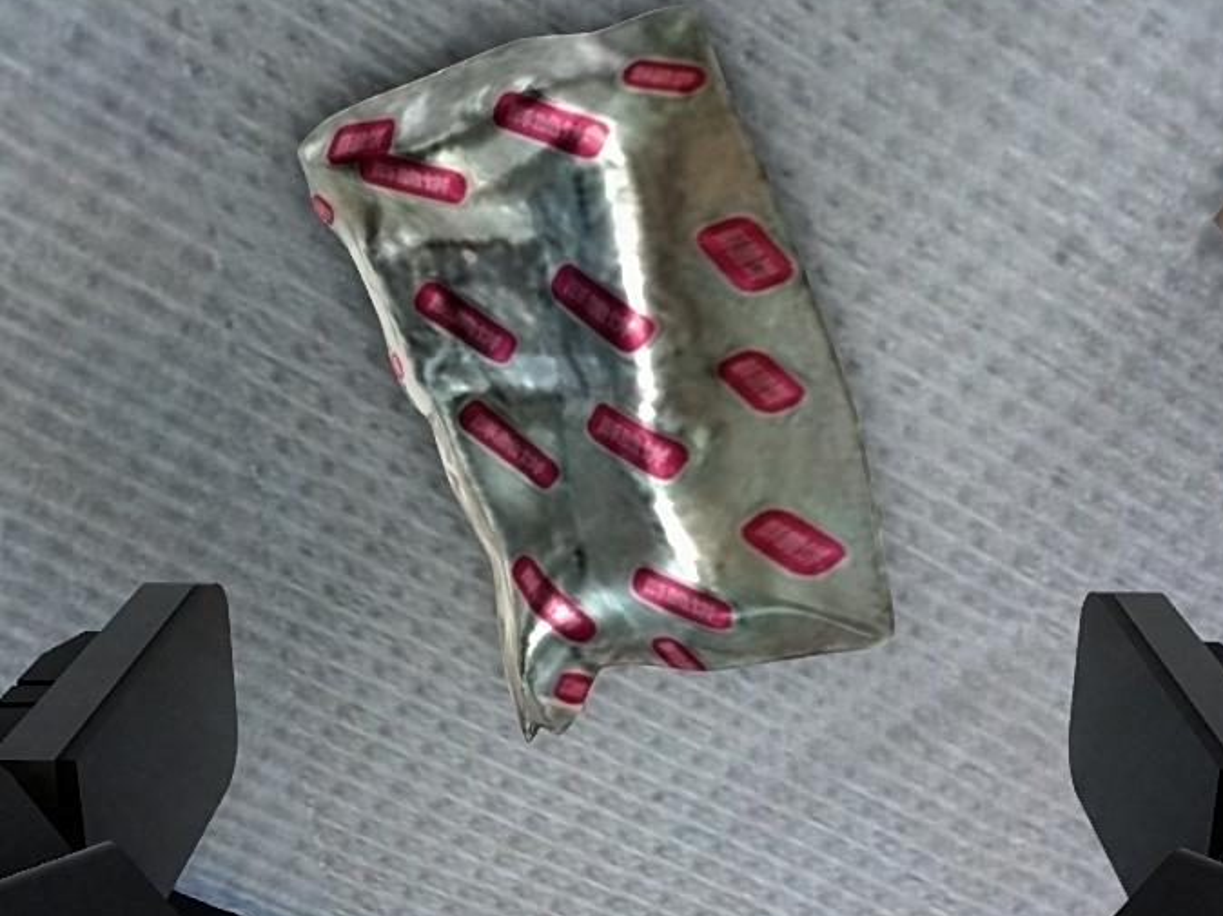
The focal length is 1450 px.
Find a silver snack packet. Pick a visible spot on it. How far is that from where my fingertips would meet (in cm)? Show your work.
Where the fingertips would meet: pixel (656, 648), depth ≈ 15.3 cm
Silver snack packet: pixel (583, 409), depth ≈ 29.8 cm
Ahead = object depth - fingertip depth = 29.8 - 15.3 = 14.5 cm
Right of the fingertips ≈ -1.9 cm
Down from the fingertips ≈ -2.6 cm
Total distance = sqrt(ahead^2 + right^2 + down^2) = sqrt(14.5^2 + (-1.9)^2 + (-2.6)^2) = 14.9 cm
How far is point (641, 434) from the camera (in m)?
0.294
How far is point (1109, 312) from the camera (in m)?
0.324
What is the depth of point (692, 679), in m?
0.367
